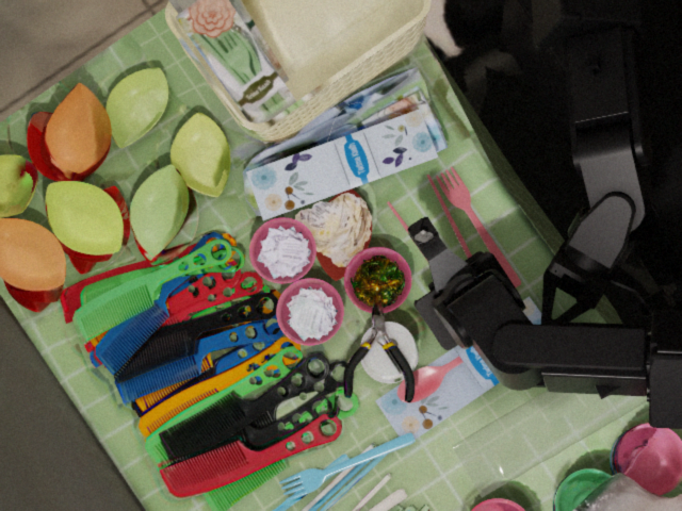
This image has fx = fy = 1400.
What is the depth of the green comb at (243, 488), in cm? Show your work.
True size ~ 9.0 cm
Endpoints: (209, 504), (281, 472)
Size in the image = sqrt((281 - 209)**2 + (504 - 472)**2) = 79 px
Depth = focal length * true size / size in the image = 1400 * 9.0 / 79 = 159.5 cm
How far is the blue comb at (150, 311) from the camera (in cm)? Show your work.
True size ~ 14.0 cm
Endpoints: (101, 361), (187, 275)
Size in the image = sqrt((187 - 101)**2 + (361 - 275)**2) = 122 px
Depth = focal length * true size / size in the image = 1400 * 14.0 / 122 = 160.7 cm
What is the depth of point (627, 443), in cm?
151.9
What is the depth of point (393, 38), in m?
1.572
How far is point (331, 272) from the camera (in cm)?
162.3
